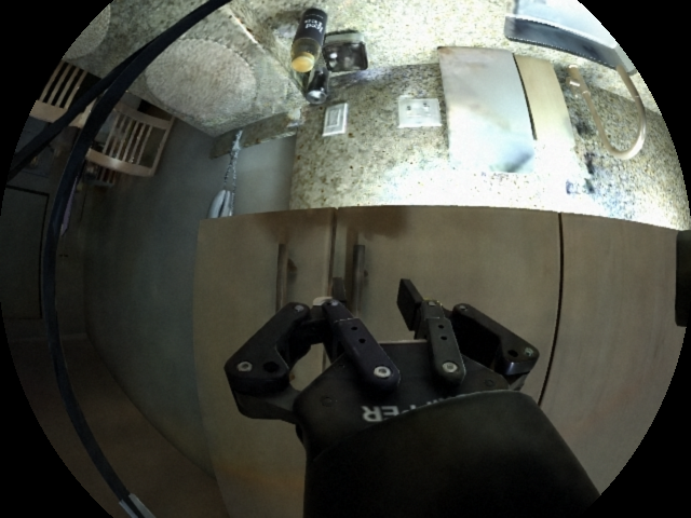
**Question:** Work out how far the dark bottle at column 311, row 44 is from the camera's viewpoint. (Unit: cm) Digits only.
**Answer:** 36.8

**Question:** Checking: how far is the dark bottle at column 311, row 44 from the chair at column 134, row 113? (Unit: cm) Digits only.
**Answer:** 121.2

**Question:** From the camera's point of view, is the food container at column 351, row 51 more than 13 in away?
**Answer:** Yes

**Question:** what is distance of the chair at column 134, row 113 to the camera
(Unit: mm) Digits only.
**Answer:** 776

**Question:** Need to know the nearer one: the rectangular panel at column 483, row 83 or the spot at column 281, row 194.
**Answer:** rectangular panel at column 483, row 83

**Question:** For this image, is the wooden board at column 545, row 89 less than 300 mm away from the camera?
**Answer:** No

